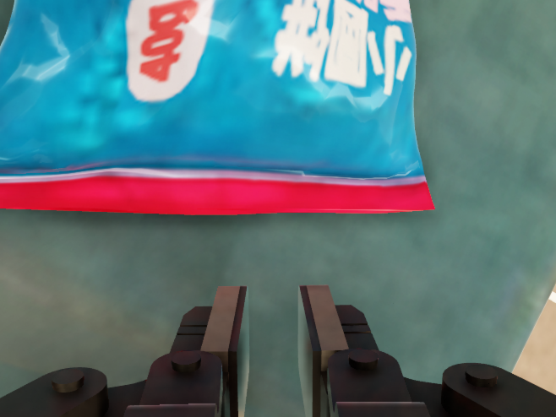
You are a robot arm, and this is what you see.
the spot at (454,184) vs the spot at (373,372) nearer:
The spot at (373,372).
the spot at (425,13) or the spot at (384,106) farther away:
The spot at (425,13).
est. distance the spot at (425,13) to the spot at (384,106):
55 mm.
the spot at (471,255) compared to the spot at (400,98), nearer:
The spot at (400,98).
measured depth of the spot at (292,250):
207 mm.
